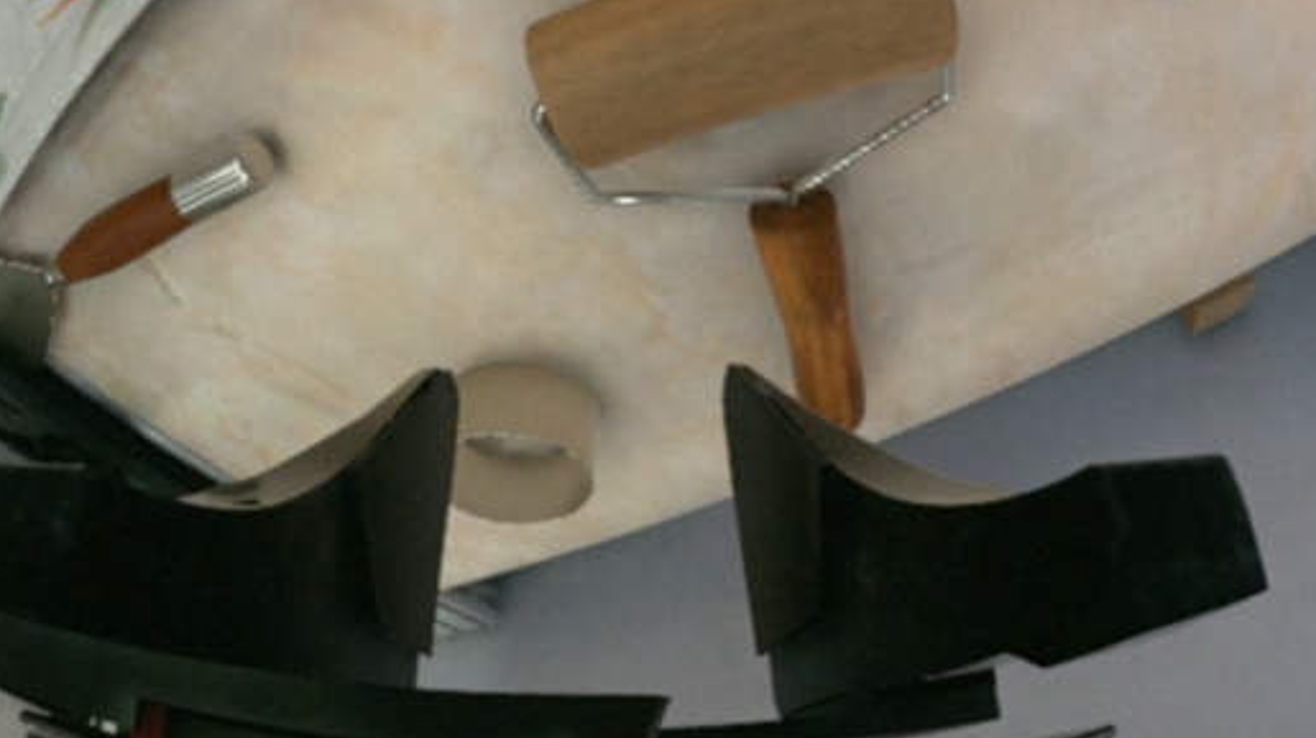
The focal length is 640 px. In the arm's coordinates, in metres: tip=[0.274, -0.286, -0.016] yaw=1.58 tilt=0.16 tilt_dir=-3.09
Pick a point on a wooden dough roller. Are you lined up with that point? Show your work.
Wooden dough roller: pixel (747, 60)
Spot straight below the gripper: (593, 190)
Error right in the image ≈ 0.034 m
Error up in the image ≈ 0.060 m
Image right, in the arm's axes = (cos(yaw), sin(yaw)) = (cos(1.58), sin(1.58)) = (-0.009, 1.000)
Image up, in the arm's axes = (-sin(yaw), cos(yaw)) = (-1.000, -0.009)
Move = error right × image right + error up × image up = 0.034 × (-0.009, 1.000) + 0.060 × (-1.000, -0.009) = (-0.060, 0.033) m
Goal = tip + move = (0.274, -0.286) + (-0.060, 0.033) = (0.214, -0.253) m
Distance to move = √((-0.060)² + 0.033²) = 0.068 m
Lined up (within 0.02 m)? 0.068 ≥ 0.02, so no
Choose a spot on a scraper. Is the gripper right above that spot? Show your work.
Scraper: pixel (149, 223)
Spot straight below the gripper: (593, 190)
Error right in the image ≈ -0.147 m
Error up in the image ≈ 0.014 m (measured in the arm's xy plane; from this camera angle, the point appears below the landing spot)
Image right, in the arm's axes = (cos(yaw), sin(yaw)) = (cos(1.58), sin(1.58)) = (-0.009, 1.000)
Image up, in the arm's axes = (-sin(yaw), cos(yaw)) = (-1.000, -0.009)
Move = error right × image right + error up × image up = -0.147 × (-0.009, 1.000) + 0.014 × (-1.000, -0.009) = (-0.013, -0.147) m
Goal = tip + move = (0.274, -0.286) + (-0.013, -0.147) = (0.261, -0.433) m
Distance to move = √((-0.013)² + (-0.147)²) = 0.148 m
Lined up (within 0.02 m)? 0.148 ≥ 0.02, so no
